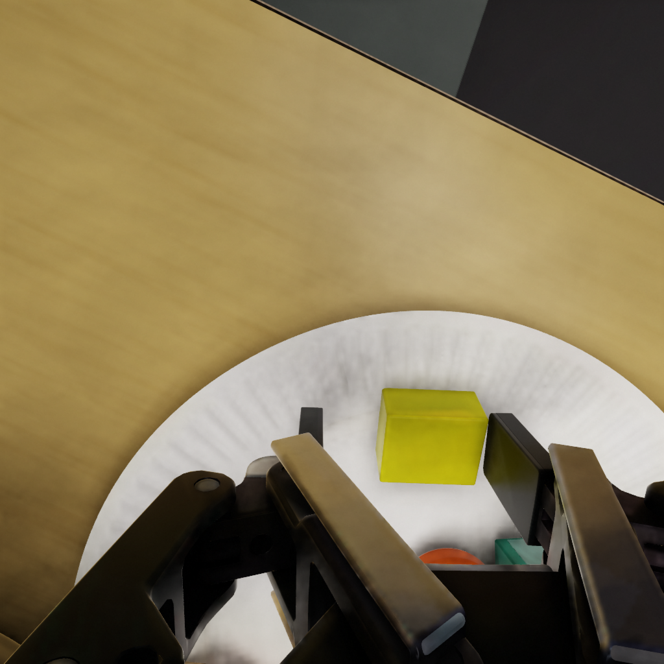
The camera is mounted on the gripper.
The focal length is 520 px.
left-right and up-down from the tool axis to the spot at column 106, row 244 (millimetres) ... left by 101; up by 58
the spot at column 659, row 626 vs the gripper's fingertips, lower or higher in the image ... lower
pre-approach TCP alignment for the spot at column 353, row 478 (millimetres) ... left by 15; down by 23
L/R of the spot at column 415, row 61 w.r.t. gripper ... right
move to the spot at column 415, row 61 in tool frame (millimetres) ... right by 29; up by 146; forward by 164
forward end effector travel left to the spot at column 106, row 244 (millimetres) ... 32
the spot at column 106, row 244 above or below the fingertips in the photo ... above
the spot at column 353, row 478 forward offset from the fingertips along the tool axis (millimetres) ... 13
